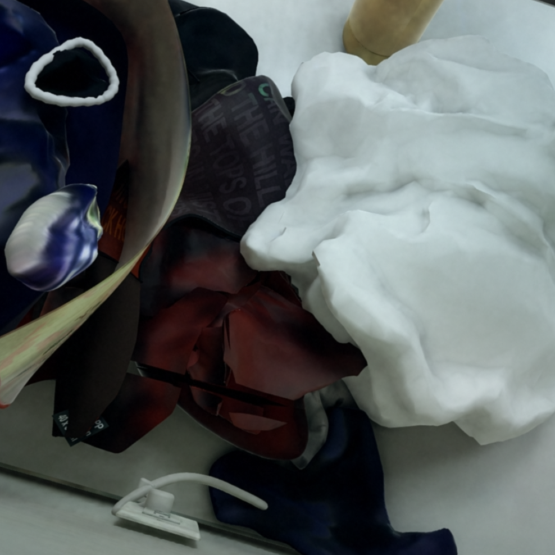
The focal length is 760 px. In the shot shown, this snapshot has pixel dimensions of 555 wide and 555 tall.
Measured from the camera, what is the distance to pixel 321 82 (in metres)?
0.806

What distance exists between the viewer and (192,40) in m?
0.831

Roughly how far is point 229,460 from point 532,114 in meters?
0.466

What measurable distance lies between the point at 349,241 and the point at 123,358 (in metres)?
0.228

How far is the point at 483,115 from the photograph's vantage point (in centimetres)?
72.6

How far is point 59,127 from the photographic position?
60.0 cm

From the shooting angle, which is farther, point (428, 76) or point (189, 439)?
point (189, 439)

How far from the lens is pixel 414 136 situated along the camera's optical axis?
0.734 metres

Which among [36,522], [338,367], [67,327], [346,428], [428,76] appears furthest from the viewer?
[346,428]

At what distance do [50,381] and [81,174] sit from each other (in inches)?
11.18

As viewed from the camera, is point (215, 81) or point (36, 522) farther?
point (215, 81)

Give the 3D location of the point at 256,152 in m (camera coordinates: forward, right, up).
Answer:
(0.785, -0.021, 0.129)

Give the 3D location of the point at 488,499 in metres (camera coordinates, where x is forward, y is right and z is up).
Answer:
(0.851, 0.236, -0.248)

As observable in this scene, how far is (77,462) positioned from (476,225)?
0.471 m

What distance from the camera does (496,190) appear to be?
72.4cm

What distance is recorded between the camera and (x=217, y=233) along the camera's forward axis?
2.601 feet

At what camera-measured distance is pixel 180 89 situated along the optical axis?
60.9cm

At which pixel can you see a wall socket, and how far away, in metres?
(170, 526), 0.594 metres
